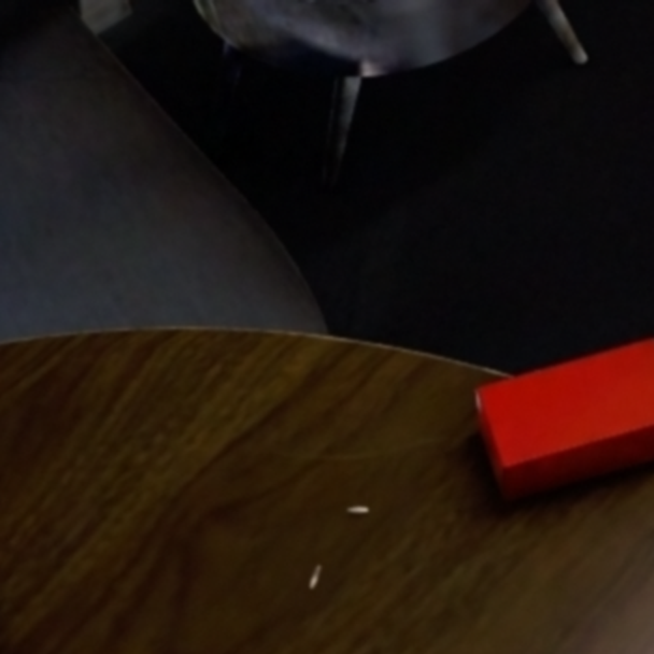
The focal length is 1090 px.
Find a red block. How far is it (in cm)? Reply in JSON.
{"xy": [580, 438], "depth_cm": 33.0}
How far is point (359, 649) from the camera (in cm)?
33.8
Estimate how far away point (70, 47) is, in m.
1.45
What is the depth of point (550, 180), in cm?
169.0
